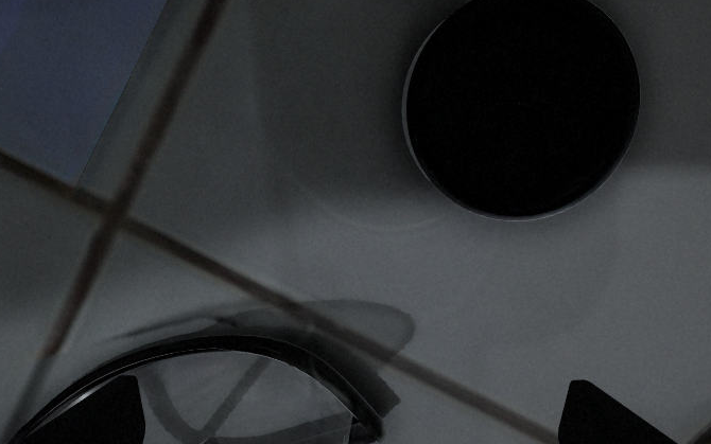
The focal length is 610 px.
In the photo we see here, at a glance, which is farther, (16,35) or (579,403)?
(16,35)

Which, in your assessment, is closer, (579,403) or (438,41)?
(579,403)

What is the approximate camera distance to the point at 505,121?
7.27 inches

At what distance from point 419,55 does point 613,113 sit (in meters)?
0.063

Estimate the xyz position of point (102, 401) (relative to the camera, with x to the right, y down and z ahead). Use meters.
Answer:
(-0.041, 0.029, 0.099)

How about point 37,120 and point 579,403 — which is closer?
point 579,403

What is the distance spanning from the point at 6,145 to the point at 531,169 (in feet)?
0.524

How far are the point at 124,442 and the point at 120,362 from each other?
0.098 metres

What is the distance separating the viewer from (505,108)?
18.4 cm

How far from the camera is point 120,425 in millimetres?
104

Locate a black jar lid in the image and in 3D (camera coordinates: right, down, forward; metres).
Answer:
[492, 98], at (0.041, -0.037, 0.183)

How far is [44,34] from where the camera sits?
179 millimetres

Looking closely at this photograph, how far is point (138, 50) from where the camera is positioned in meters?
0.180

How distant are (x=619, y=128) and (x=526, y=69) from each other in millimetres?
31

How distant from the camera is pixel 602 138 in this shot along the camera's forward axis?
186 mm

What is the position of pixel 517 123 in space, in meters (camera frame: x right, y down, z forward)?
(0.049, -0.030, 0.185)

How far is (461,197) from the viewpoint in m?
0.180

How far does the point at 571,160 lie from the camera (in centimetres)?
18.7
